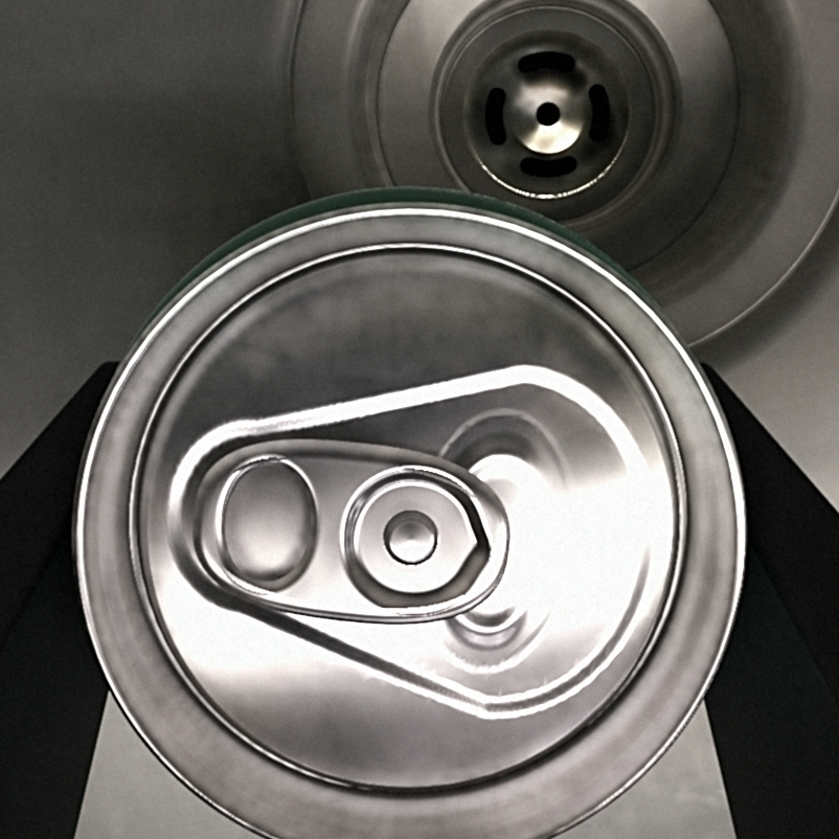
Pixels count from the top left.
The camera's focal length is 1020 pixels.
Query: Sideways, where's the drain strainer at [545, 82] compared to the fingertips?
Result: right 3.6 cm
Query: Report the distance the drain strainer at [545, 82] lies ahead of the fingertips along the gripper's heading.
Result: about 14.0 cm
